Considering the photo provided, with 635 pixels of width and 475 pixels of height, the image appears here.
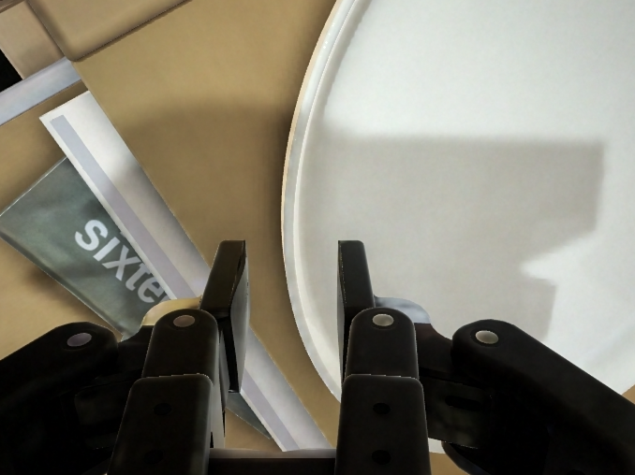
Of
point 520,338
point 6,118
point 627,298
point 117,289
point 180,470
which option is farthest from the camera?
point 627,298

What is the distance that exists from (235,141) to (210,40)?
0.101 ft

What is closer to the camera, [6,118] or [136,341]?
[136,341]

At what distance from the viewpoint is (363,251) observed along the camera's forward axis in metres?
0.147

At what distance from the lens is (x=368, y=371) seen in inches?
3.81

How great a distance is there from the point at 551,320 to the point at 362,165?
0.447 feet

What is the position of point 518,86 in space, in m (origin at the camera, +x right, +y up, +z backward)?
(0.072, 0.054, -0.210)

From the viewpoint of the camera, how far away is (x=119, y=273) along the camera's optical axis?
215 millimetres

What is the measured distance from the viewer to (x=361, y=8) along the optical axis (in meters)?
0.172

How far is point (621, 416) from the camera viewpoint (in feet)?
0.286

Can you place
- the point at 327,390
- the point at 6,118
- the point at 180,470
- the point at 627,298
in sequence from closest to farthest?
the point at 180,470 → the point at 6,118 → the point at 327,390 → the point at 627,298

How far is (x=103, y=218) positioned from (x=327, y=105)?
88 mm

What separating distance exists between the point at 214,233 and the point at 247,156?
2.8 centimetres

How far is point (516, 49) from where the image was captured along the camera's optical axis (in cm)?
20.3

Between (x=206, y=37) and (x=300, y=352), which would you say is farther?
(x=300, y=352)

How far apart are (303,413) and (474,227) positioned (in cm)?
12.0

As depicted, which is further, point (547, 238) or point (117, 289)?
point (547, 238)

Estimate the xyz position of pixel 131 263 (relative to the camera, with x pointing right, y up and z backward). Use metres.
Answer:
(-0.068, -0.009, -0.215)

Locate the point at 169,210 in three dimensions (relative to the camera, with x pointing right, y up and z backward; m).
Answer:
(-0.053, 0.010, -0.209)

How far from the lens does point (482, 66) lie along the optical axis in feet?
0.656

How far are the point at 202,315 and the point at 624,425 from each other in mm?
73

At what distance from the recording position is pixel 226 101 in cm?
17.5

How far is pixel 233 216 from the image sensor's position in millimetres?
192
